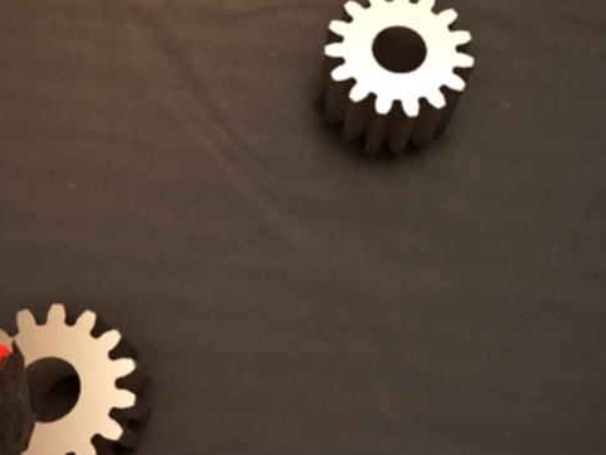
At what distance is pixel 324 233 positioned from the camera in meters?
0.231

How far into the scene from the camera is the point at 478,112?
0.806 ft

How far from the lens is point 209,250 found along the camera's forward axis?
0.228m

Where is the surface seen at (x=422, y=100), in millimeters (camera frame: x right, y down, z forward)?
(33, -35, 220)

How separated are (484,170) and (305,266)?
6.2 centimetres

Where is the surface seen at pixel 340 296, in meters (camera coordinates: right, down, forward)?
(0.011, 0.020, 0.225)

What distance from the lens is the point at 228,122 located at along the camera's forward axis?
0.242 m

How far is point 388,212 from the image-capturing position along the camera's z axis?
0.234 metres

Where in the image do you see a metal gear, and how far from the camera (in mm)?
(72,342), 192 mm

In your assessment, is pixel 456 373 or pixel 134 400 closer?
pixel 134 400

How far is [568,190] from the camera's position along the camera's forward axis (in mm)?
238

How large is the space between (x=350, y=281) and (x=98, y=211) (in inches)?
2.99

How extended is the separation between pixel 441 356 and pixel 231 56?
11.2 centimetres

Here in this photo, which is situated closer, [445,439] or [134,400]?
[134,400]

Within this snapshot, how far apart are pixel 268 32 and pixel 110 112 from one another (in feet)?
0.184

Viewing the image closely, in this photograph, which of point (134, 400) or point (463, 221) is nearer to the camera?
point (134, 400)

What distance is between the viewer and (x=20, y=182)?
0.764 ft

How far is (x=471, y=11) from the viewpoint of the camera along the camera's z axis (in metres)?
0.258
